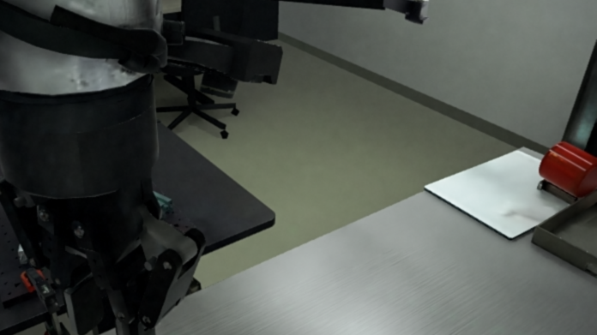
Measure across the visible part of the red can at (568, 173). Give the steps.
True size ≈ 7.8 cm
Opposite edges: (561, 188), (582, 150)
Apparent size = √((582 − 561)² + (188 − 150)²) = 43 px
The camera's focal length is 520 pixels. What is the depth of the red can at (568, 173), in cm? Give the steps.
Distance = focal length × true size ÷ apparent size = 520 × 7.8 ÷ 43 = 94.3 cm
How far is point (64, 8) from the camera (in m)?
0.183
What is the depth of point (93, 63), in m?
0.198
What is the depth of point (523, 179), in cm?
105.2
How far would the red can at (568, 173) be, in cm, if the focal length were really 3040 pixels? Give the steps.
Distance = focal length × true size ÷ apparent size = 3040 × 7.8 ÷ 43 = 551.4 cm
